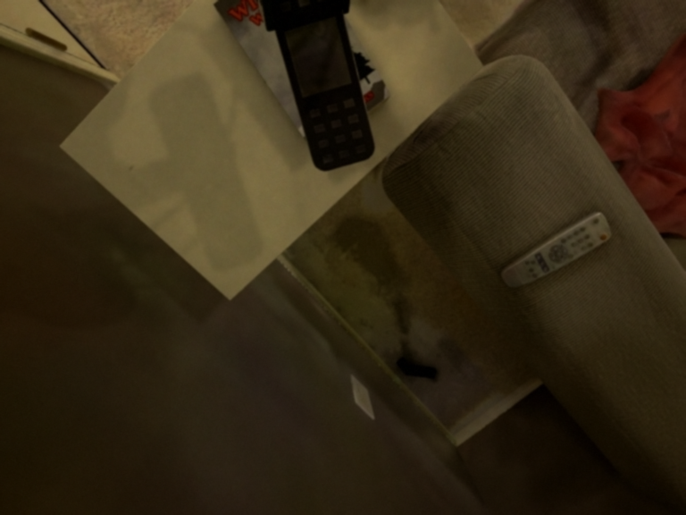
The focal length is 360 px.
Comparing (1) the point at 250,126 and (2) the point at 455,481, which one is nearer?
(1) the point at 250,126

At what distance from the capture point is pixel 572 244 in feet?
1.73

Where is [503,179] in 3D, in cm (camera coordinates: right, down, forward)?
(23.8, -11.6, 52.7)

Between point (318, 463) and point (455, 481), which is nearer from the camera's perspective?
point (318, 463)

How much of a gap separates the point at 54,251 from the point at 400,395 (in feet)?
3.65

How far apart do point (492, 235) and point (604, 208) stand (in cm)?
16.7

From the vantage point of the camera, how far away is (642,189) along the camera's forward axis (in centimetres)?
79.7

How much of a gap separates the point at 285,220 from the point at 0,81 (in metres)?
0.52

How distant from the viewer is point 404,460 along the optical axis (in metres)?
0.85

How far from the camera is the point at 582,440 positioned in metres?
1.13

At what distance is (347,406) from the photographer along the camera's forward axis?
2.602 ft

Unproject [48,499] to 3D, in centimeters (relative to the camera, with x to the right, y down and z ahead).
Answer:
(-20.5, 16.9, 24.8)

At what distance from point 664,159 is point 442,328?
0.80 metres

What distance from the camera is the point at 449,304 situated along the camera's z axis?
130.8cm

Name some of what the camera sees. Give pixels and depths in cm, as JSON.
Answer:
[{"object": "long black remote control", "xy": [317, 62], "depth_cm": 27.3}]

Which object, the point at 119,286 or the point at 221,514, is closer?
the point at 221,514

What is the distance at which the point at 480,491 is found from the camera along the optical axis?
4.030 ft

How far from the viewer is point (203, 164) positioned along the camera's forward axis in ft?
1.38
